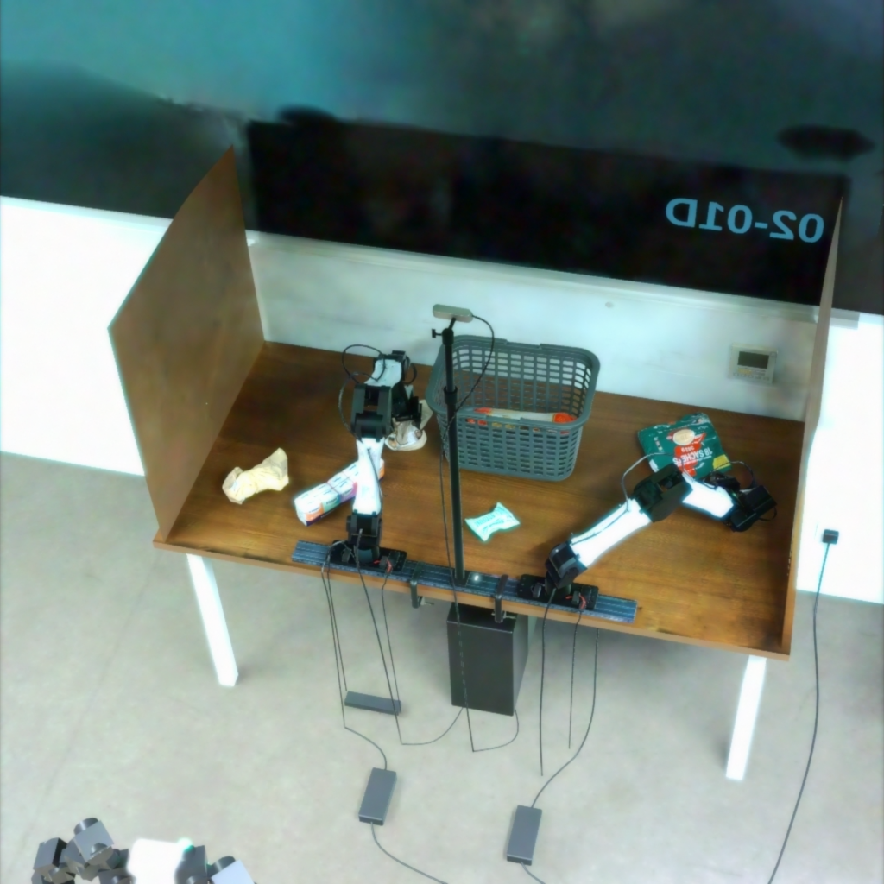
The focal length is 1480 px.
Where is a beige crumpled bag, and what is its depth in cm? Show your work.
Position in the image: (278, 473)
Edges: (225, 493), (287, 466)
Size in pixels = √((287 - 225)² + (493 - 466)²) = 68 px
Real size ≈ 18.5 cm
Depth = focal length × real size / size in pixels = 1480 × 18.5 / 68 = 402.6 cm
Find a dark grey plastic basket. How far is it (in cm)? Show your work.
Position in the image: (530, 450)
Edges: (516, 476), (535, 344)
Size in pixels = √((535 - 516)² + (476 - 344)²) = 133 px
Real size ≈ 36.1 cm
Depth = focal length × real size / size in pixels = 1480 × 36.1 / 133 = 401.7 cm
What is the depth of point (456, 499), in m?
3.533
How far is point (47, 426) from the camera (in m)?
5.061
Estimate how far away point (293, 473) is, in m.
4.091
